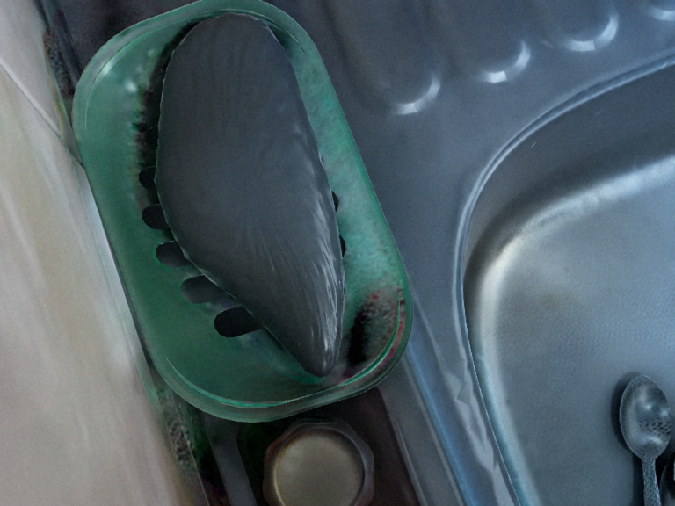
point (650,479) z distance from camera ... 0.459 m
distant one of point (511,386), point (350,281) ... point (511,386)
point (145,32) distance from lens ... 0.331 m
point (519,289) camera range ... 0.487 m
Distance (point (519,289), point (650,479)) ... 0.115 m
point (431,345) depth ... 0.372 m
